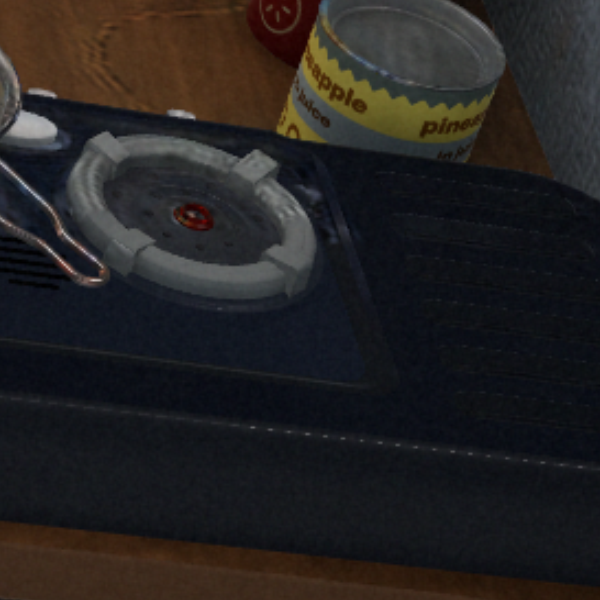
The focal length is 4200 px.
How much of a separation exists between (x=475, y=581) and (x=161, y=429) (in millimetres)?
121

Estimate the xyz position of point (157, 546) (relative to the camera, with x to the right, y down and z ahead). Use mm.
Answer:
(-43, 75, 1278)

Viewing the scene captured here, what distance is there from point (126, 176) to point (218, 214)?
33 mm

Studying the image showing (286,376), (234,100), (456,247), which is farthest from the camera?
(234,100)

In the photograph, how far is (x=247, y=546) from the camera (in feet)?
4.23

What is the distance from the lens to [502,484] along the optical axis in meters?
1.30

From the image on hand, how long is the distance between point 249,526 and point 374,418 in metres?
0.05

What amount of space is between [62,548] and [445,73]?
262 mm

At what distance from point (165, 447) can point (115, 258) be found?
0.08 metres

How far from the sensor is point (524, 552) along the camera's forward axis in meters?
1.31

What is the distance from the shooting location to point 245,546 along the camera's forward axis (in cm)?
128.9

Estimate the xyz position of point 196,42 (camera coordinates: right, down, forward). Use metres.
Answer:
(-0.038, -0.094, 1.529)

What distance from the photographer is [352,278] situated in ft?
4.44

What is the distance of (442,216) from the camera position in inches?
55.09

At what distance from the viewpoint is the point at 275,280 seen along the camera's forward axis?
1.33m

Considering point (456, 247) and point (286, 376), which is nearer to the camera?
point (286, 376)

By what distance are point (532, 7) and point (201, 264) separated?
31.3 cm

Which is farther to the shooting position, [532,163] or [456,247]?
[532,163]

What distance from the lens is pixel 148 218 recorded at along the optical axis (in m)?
1.34

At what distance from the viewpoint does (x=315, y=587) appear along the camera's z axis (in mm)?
1290

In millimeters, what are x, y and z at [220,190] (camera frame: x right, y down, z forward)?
(-26, -36, 1372)

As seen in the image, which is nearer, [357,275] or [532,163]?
[357,275]

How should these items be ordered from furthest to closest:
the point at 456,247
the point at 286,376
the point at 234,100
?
1. the point at 234,100
2. the point at 456,247
3. the point at 286,376
